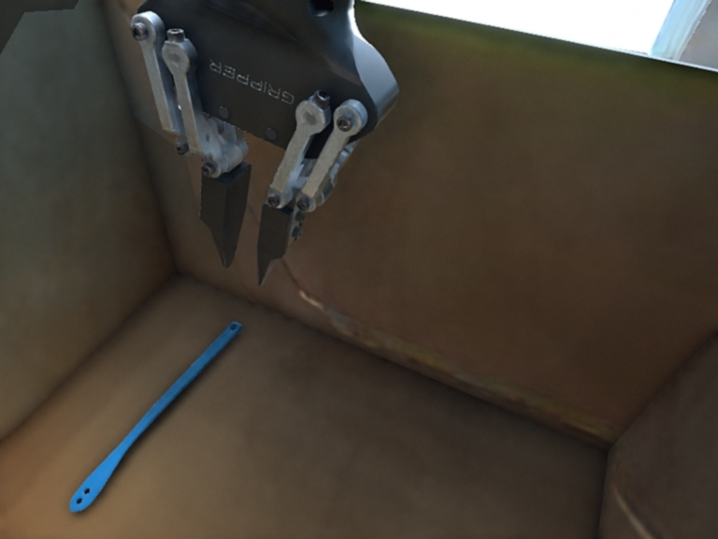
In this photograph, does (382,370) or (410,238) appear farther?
(382,370)

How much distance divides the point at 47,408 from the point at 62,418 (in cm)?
1.3

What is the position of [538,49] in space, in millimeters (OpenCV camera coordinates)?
(68, -83, 176)

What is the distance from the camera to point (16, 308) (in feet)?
0.82

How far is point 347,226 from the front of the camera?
26.7cm

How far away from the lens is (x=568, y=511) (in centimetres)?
26.2

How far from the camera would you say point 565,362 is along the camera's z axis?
261 mm

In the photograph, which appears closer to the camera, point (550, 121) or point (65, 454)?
point (550, 121)

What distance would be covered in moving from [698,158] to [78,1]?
286 mm

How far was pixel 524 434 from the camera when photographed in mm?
293

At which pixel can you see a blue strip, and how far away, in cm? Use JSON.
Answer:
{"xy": [104, 473], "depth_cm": 25.5}

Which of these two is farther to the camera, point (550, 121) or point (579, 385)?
point (579, 385)

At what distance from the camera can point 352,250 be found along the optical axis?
277mm

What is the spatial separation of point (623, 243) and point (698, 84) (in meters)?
0.07

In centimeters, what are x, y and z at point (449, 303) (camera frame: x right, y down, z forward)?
(5.3, 2.0, 27.0)

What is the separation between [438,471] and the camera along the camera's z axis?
273mm

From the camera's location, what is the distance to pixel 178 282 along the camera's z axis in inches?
14.29
